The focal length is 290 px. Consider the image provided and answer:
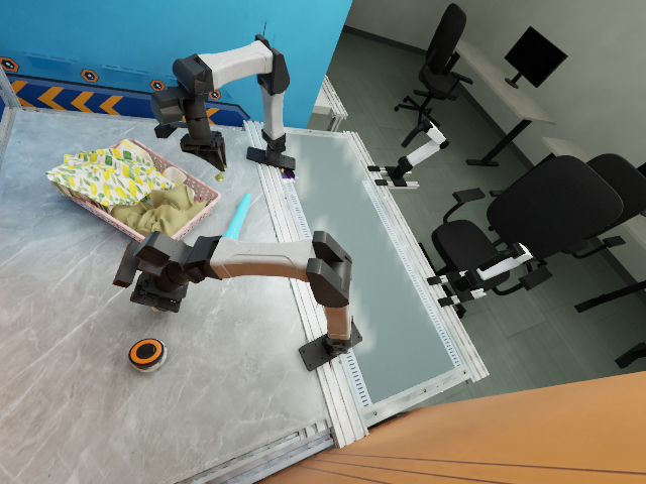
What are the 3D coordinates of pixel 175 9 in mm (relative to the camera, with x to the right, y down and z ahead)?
(-449, -706, 872)

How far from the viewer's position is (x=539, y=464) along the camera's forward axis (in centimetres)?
28.3

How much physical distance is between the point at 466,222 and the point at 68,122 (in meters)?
2.095

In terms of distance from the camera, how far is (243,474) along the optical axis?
25.89 inches

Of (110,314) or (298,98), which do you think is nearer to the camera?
(110,314)

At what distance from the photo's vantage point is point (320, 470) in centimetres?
57.1

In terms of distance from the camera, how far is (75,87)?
95.6cm

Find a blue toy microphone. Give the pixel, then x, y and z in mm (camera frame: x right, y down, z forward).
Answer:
(240, 214), at (-270, -91, 943)

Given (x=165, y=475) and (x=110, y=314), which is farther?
(x=110, y=314)

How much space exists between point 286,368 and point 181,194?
0.577 meters

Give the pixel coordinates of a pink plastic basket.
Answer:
(158, 158)

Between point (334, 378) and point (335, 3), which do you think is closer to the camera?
point (334, 378)

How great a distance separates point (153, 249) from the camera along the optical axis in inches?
20.59

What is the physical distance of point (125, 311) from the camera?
0.709m

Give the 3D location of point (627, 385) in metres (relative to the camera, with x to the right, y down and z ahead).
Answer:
(0.438, 0.207, 0.414)

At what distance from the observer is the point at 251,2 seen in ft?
3.016

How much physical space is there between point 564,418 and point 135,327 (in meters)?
0.836

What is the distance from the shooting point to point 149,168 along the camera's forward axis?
82.9 cm

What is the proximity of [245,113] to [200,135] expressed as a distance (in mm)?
552
